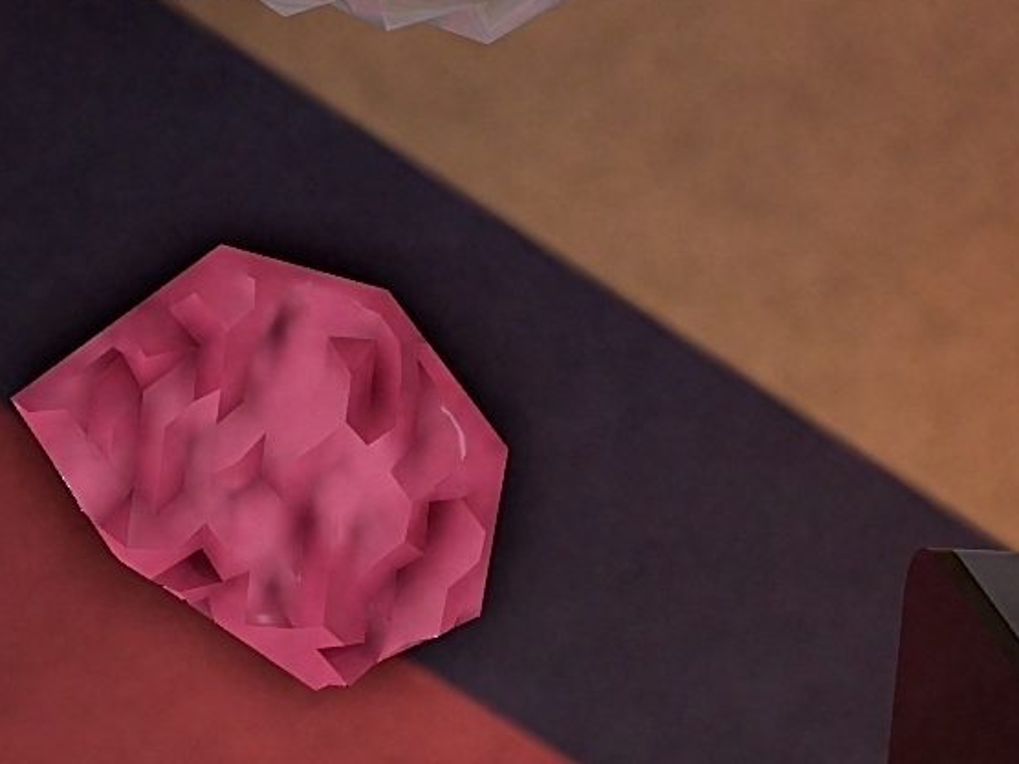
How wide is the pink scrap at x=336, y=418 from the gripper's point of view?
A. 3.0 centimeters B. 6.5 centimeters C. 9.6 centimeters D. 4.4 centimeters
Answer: D. 4.4 centimeters
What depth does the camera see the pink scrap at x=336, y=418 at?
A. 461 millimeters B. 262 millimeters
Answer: B. 262 millimeters
